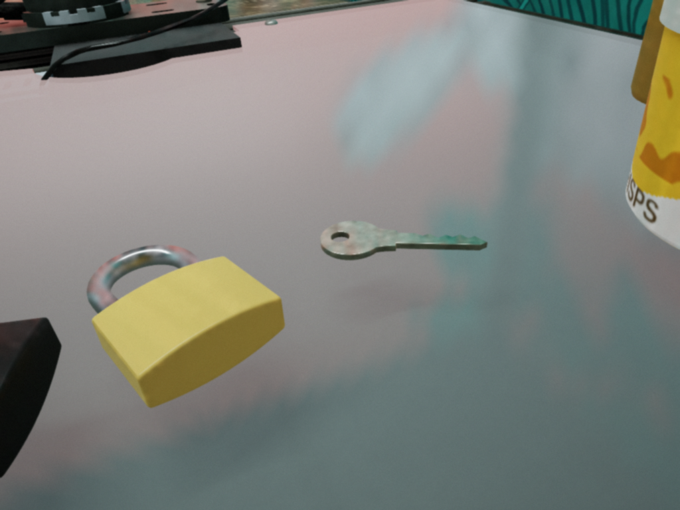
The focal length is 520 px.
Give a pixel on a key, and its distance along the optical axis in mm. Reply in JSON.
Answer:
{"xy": [360, 235], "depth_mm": 133}

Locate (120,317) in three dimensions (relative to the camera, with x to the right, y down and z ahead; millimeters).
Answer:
(-41, 12, 97)

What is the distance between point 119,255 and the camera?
0.394 feet

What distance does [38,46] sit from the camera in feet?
1.09

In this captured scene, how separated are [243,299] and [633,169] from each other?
0.11 m

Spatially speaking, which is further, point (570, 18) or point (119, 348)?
point (570, 18)

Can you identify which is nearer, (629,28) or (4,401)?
(4,401)

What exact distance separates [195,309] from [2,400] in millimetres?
33

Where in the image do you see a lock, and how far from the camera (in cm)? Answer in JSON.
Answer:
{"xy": [216, 296], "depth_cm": 10.0}

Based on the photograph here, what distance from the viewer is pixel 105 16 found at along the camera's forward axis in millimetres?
343

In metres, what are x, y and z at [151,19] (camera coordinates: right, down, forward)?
(-0.128, -0.160, 0.350)

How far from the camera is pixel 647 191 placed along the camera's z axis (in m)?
0.13

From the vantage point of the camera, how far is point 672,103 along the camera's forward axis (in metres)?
0.11

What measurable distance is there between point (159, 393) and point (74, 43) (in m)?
0.33

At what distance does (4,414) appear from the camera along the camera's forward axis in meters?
0.08

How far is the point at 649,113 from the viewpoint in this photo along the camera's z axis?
124mm

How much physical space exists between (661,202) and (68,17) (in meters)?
0.36

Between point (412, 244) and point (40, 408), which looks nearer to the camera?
point (40, 408)

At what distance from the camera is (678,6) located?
10.7 centimetres
